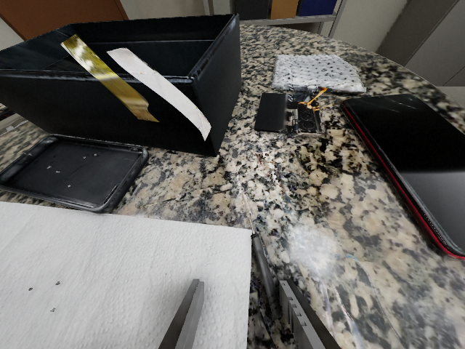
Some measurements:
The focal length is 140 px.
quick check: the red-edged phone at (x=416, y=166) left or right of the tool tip Right.
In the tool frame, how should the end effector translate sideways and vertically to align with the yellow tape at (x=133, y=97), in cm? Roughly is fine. Shift 8 centimeters to the left and 12 centimeters up.
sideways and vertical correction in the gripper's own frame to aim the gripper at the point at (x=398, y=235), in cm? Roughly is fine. The in-plane displacement from the gripper axis to the point at (x=398, y=235) amounts to 11 centimeters to the right and 3 centimeters up.
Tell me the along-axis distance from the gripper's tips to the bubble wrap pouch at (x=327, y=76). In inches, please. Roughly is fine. I'd say 3 inches.
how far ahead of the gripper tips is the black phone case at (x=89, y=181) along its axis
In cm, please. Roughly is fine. 5 centimeters.
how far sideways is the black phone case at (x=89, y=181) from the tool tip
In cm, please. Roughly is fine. 15 centimeters to the left, approximately.
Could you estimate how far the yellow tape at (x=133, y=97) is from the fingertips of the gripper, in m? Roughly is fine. Close to 0.14 meters.
